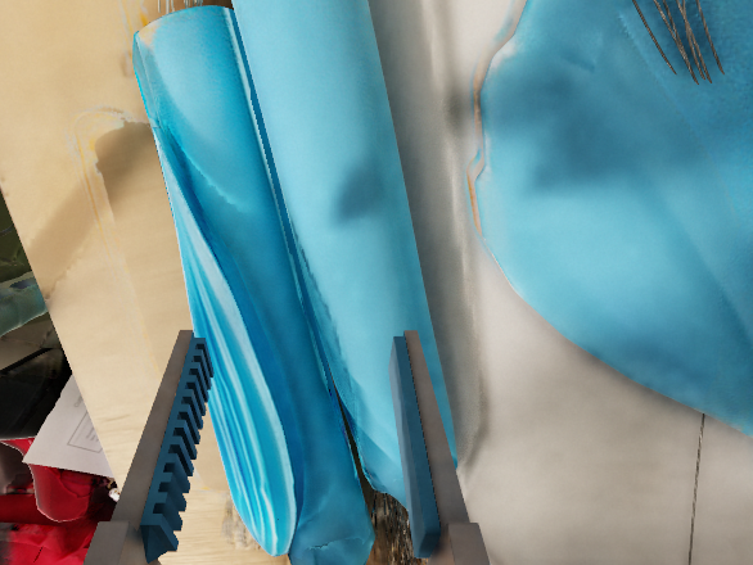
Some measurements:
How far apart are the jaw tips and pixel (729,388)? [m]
0.176 m
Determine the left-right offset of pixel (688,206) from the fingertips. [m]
0.137 m right
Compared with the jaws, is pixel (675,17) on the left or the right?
right
